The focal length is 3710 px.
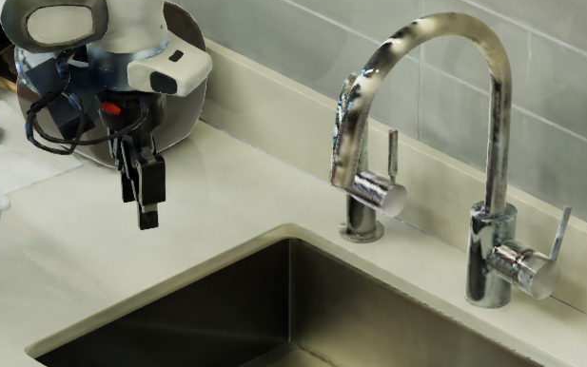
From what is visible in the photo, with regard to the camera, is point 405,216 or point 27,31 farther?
point 405,216

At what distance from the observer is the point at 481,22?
3946 mm

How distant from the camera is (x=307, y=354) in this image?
434.4 cm

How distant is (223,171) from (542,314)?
483 millimetres

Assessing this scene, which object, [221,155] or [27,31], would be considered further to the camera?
[221,155]

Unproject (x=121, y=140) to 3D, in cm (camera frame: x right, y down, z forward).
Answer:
(-18.6, -4.7, 401.9)

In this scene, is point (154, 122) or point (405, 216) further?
point (405, 216)

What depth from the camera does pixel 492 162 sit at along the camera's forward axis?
159.25 inches

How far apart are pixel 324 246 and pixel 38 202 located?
0.343 m

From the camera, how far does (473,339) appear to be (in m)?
4.121

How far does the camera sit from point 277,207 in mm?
4316

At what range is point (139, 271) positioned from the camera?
4.187 meters

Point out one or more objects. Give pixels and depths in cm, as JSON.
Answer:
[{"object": "small faucet", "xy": [376, 189], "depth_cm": 419.4}, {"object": "large faucet spout", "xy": [368, 80], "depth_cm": 387.0}]

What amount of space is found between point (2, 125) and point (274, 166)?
0.343m

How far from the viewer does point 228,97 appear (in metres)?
4.448

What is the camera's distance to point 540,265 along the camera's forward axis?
4038mm

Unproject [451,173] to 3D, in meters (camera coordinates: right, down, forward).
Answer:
(0.178, -0.011, 4.196)

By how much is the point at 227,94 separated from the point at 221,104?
21 mm
